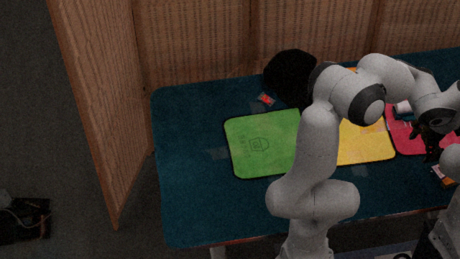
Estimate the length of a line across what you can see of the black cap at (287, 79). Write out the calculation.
True span ≈ 21.2 cm
Edge pixels: (284, 103), (292, 48)
Apparent span = √((292 − 284)² + (103 − 48)²) = 56 px
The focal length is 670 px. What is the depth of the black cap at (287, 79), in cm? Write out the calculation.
Depth = focal length × true span ÷ apparent span = 670 × 21.2 ÷ 56 = 253.6 cm
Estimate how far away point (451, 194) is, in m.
2.24
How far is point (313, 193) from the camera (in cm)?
177.5
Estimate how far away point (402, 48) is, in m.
2.86
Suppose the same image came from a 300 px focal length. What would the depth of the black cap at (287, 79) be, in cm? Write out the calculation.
Depth = focal length × true span ÷ apparent span = 300 × 21.2 ÷ 56 = 113.6 cm
